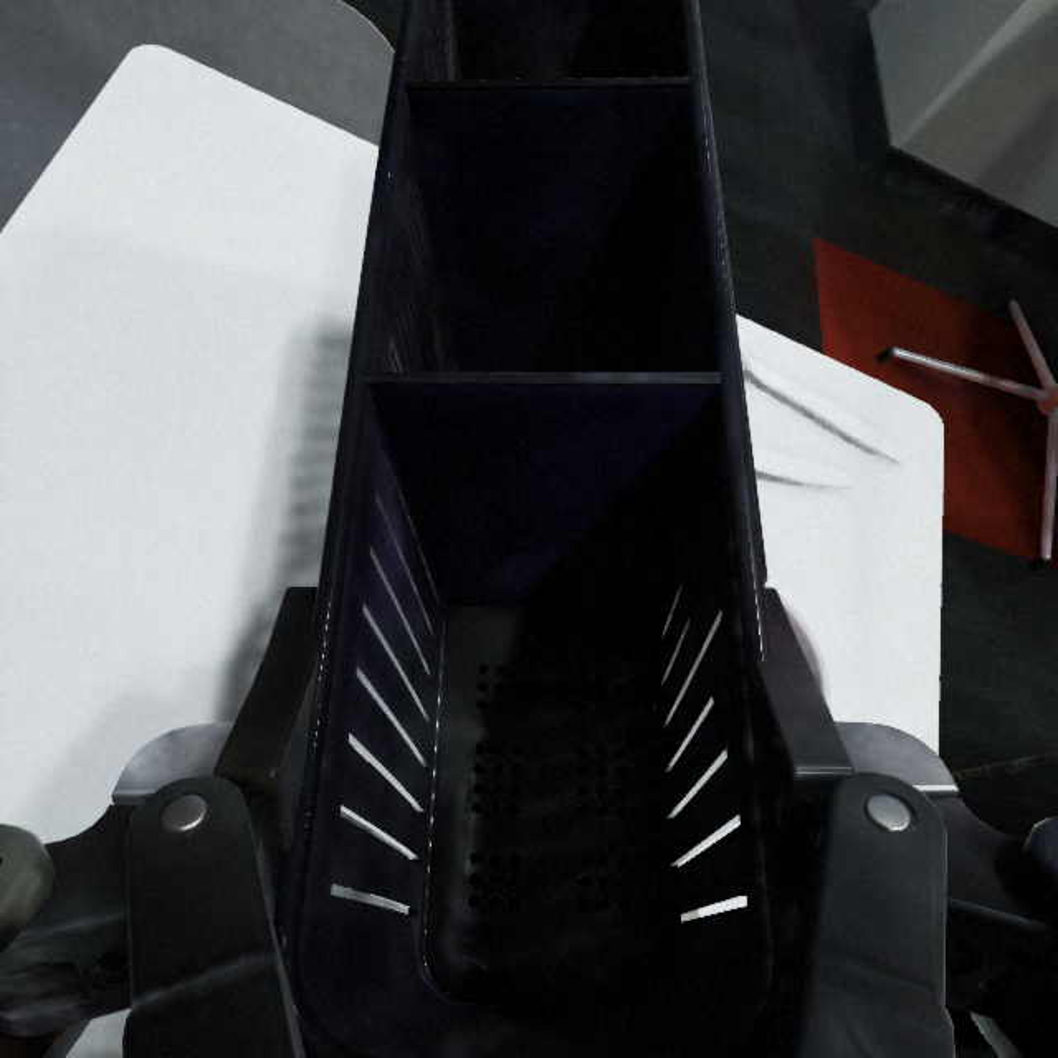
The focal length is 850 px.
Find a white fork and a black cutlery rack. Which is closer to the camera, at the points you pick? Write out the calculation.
White fork: at (776, 460), depth ≈ 39.1 cm
Black cutlery rack: at (491, 485), depth ≈ 16.2 cm
Comparison: 16.2 < 39.1
Answer: black cutlery rack
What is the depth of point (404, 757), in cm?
16.2
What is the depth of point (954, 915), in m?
0.08
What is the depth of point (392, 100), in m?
0.16
